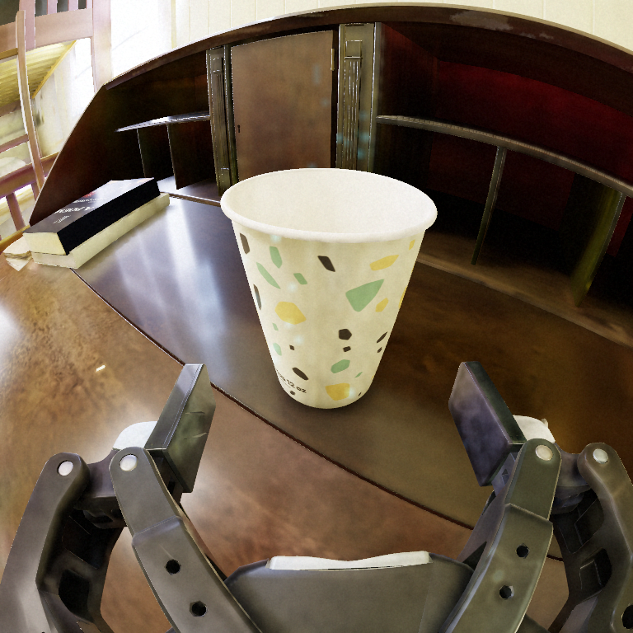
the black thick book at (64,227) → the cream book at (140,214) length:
0.126 m
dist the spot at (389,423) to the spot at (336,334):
0.074 m
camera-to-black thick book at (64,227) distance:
0.277 m
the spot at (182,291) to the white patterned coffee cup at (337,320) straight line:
0.192 m
